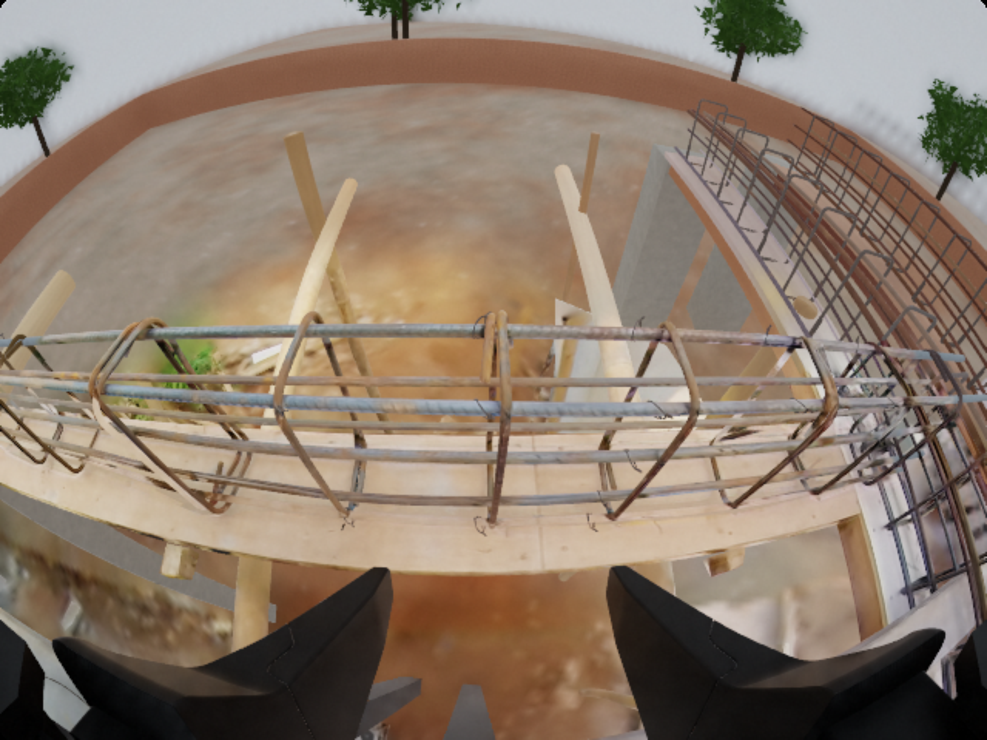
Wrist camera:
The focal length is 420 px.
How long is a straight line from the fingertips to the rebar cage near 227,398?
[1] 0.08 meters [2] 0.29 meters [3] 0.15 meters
2
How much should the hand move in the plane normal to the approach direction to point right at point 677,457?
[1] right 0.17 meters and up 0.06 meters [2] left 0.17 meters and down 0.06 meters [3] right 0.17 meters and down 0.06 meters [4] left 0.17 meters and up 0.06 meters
3
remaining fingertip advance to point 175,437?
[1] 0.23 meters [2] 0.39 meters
1
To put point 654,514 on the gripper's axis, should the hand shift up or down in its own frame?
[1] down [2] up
1
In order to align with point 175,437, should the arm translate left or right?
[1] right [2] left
2
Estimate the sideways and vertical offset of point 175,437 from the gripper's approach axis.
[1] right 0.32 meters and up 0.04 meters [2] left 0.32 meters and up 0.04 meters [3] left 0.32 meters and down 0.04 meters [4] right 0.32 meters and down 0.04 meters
3
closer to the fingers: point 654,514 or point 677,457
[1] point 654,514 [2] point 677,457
2
